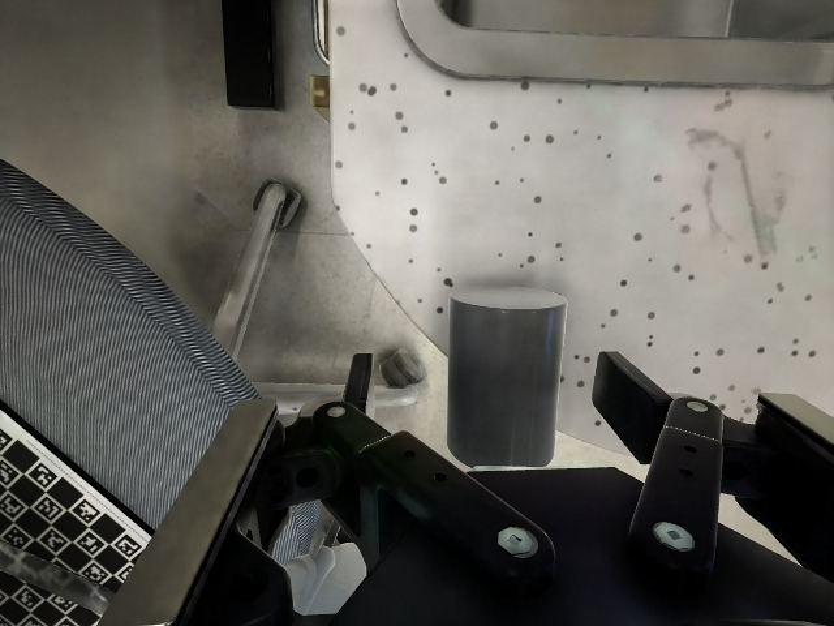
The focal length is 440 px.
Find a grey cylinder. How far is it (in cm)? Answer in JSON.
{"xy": [495, 425], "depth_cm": 15.6}
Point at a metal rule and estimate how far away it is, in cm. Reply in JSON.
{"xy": [28, 561], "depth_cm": 34.1}
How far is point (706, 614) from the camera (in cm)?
6.4
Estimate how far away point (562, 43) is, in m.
0.16
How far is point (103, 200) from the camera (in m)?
0.72
